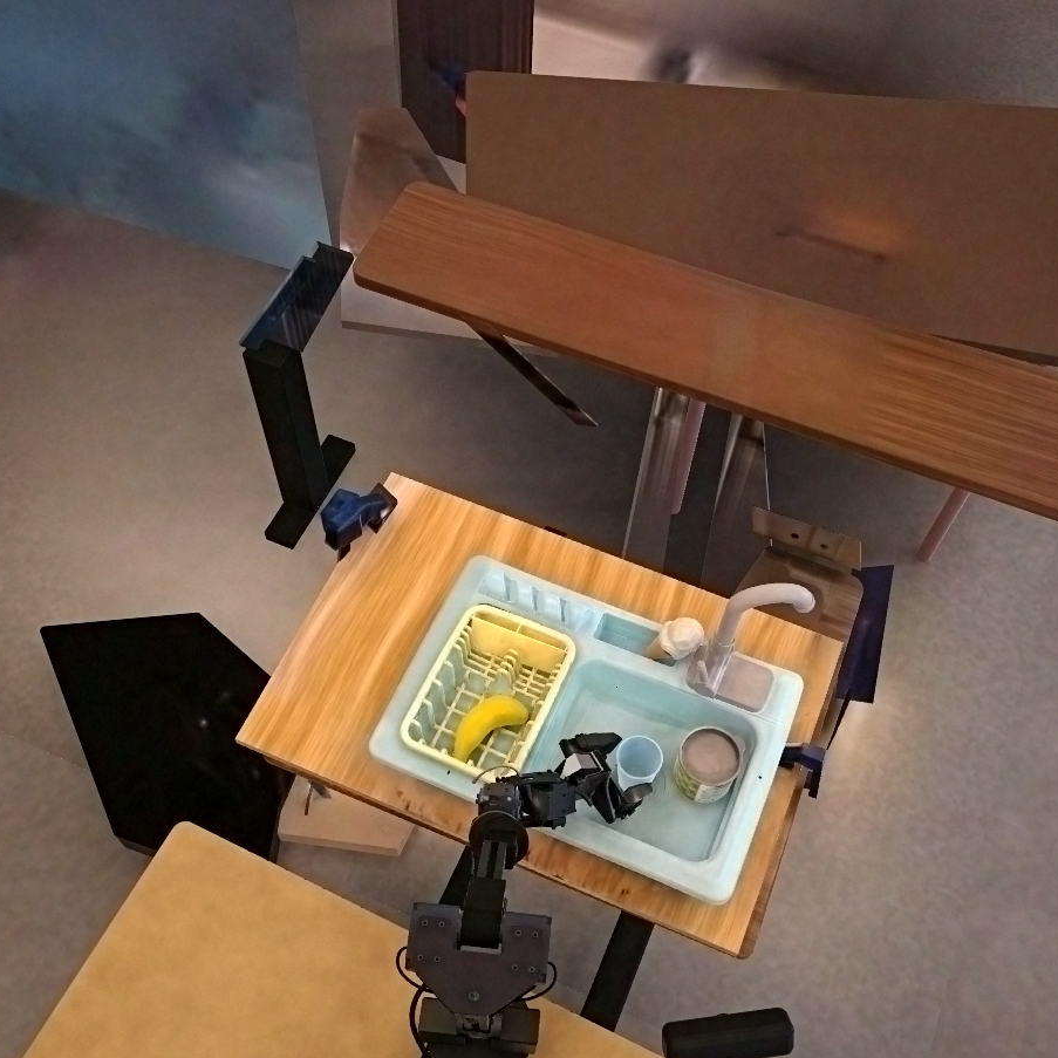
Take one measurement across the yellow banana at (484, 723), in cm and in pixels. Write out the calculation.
Actual size: about 8.2 cm
Edges: (454, 744), (518, 701)
Apparent size = sqrt((518 - 454)^2 + (744 - 701)^2) = 77 px
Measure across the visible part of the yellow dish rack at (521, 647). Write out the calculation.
Actual size: about 13.2 cm
Edges: (433, 665), (544, 719)
Apparent size = sqrt((544 - 433)^2 + (719 - 665)^2) = 123 px
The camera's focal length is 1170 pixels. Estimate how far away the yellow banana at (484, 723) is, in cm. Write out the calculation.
Depth = focal length * actual size / apparent size = 1170 * 8.2 / 77 = 124.6 cm
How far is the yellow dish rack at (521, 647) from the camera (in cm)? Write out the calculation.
Depth = focal length * actual size / apparent size = 1170 * 13.2 / 123 = 125.6 cm
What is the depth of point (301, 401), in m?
2.020
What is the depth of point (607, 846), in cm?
116.2
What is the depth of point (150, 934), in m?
1.219
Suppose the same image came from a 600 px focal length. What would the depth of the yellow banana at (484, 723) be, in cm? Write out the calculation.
Depth = focal length * actual size / apparent size = 600 * 8.2 / 77 = 63.9 cm
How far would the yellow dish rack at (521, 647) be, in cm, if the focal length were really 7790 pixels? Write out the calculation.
Depth = focal length * actual size / apparent size = 7790 * 13.2 / 123 = 836.0 cm
